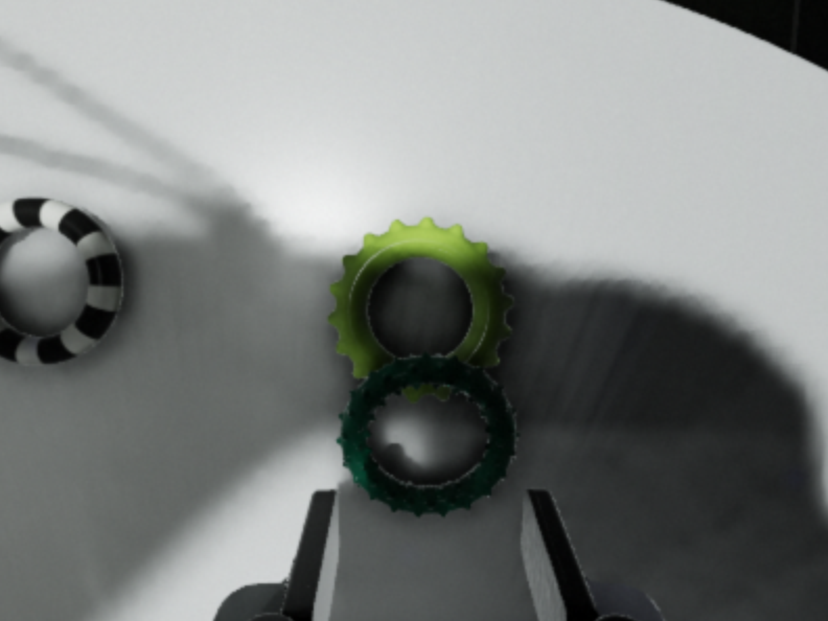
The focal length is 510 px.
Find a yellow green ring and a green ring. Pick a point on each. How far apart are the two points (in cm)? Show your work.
Yellow green ring: at (369, 352), depth ≈ 17.5 cm
Green ring: at (440, 502), depth ≈ 17.8 cm
Offset across the image ≈ 5.9 cm
Depth offset = 17.8 - 17.5 = 0.3 cm
Distance = sqrt(offset across the image^2 + depth offset^2) = sqrt(5.9^2 + 0.3^2) = 5.9 cm
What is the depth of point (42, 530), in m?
0.192
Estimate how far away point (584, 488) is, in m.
0.187
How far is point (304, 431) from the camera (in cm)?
18.9
